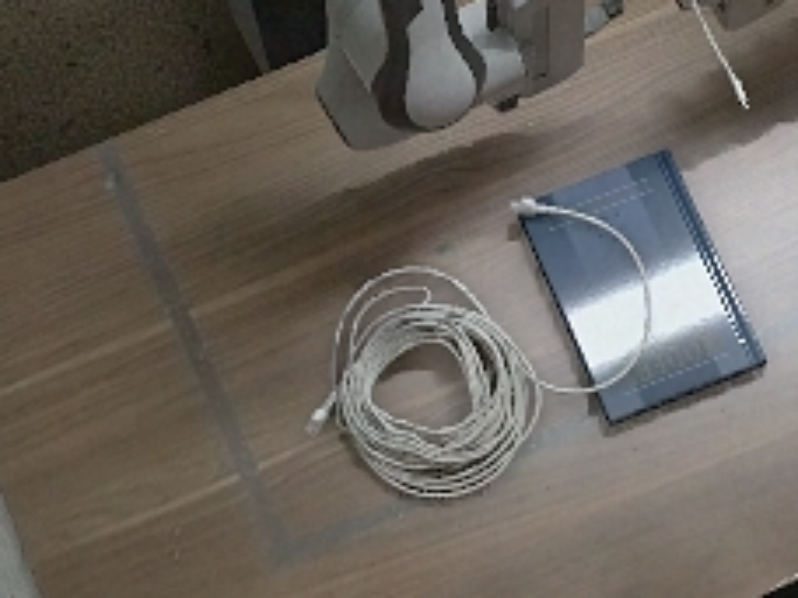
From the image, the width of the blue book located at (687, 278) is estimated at 0.16 metres.
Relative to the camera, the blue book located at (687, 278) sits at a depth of 2.20 metres.
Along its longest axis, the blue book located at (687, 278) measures 0.24 metres.
